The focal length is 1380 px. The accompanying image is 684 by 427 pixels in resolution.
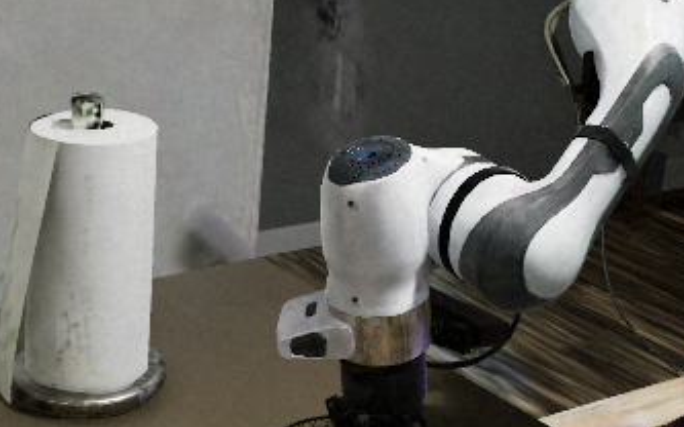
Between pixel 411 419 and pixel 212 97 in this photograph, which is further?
pixel 212 97

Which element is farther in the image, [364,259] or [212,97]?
[212,97]

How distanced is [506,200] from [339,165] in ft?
0.45

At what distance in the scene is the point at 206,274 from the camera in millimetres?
1900

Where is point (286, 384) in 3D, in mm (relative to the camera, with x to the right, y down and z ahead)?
(-64, 197, 1602)

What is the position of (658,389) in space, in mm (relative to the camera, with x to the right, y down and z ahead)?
(431, 239, 1906)

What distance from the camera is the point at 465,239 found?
110.8cm

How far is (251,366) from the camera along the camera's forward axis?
1640 millimetres

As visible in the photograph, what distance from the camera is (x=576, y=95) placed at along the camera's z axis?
1.17 metres

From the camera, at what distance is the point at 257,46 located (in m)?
2.56

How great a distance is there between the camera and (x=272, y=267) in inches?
76.36

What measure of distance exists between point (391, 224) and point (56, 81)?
1362 mm

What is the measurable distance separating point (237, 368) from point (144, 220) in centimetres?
25.5

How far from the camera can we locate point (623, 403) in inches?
73.06

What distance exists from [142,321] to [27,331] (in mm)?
126

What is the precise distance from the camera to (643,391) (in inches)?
74.65
